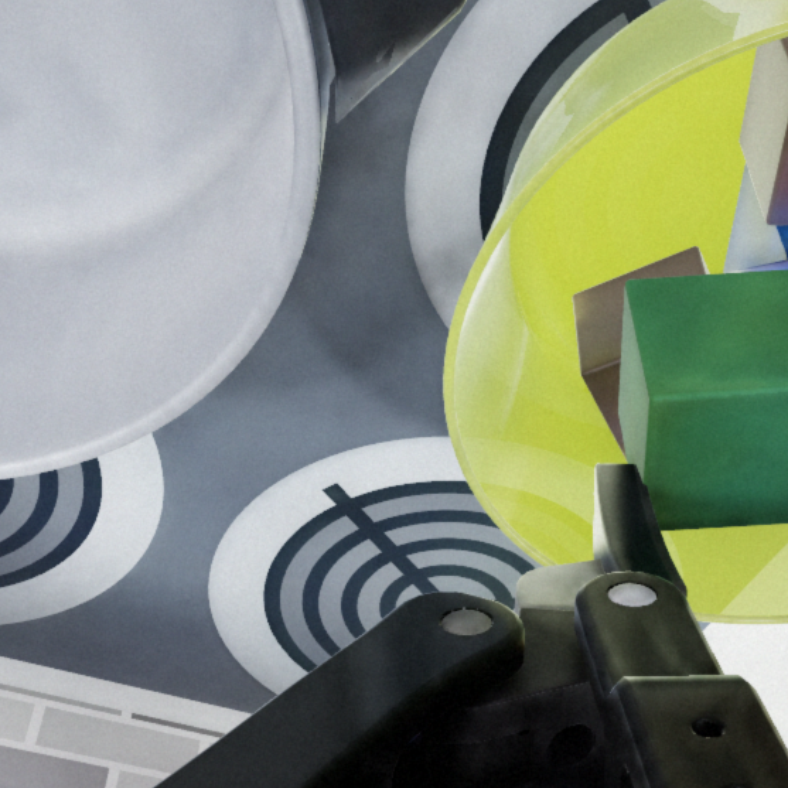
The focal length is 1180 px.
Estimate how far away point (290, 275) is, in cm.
15.2
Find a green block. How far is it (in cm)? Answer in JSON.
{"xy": [733, 401], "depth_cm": 14.7}
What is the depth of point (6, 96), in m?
0.195
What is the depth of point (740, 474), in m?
0.156
